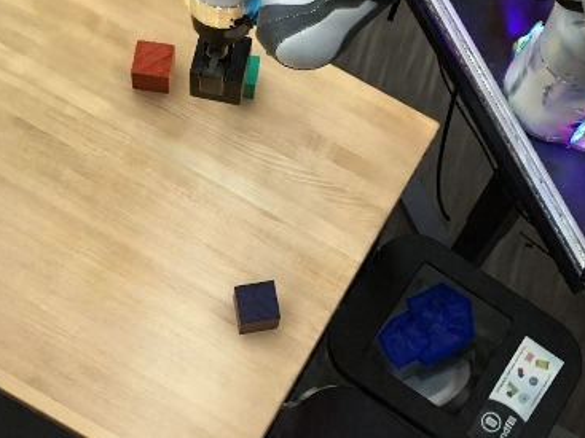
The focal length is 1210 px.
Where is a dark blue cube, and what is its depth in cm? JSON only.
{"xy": [265, 314], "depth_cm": 149.0}
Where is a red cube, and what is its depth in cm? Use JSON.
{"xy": [157, 66], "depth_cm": 159.8}
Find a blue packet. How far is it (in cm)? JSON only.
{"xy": [420, 332], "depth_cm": 210.9}
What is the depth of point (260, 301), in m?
1.495
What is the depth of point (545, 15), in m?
1.774
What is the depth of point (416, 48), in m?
2.873
